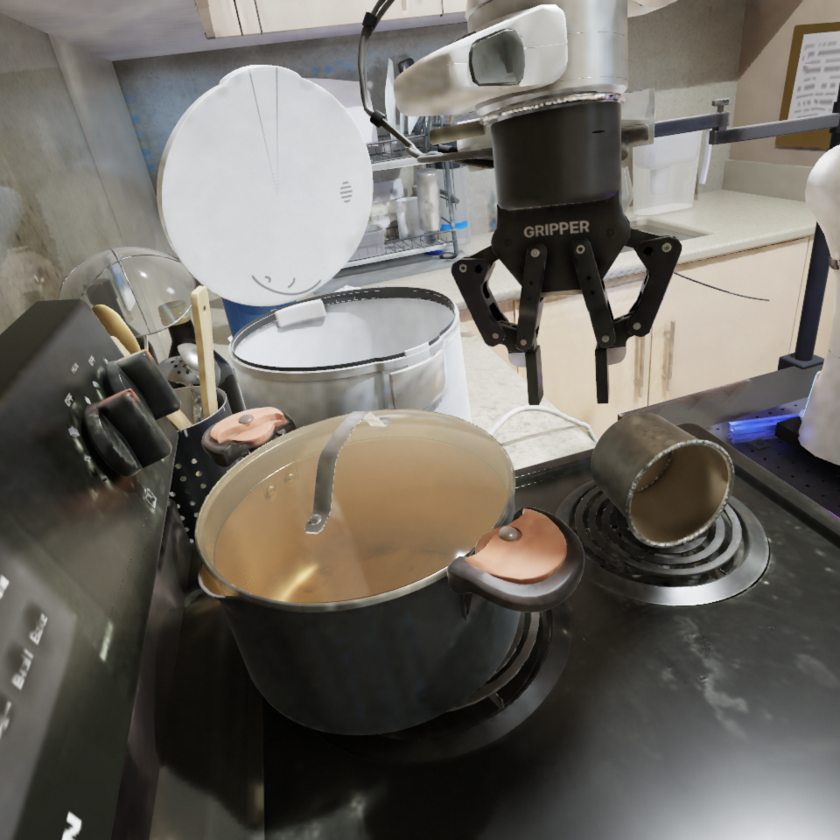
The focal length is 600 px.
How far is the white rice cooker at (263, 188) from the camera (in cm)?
69.6
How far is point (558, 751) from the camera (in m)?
0.40
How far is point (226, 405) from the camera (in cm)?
62.2
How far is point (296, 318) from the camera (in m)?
0.79
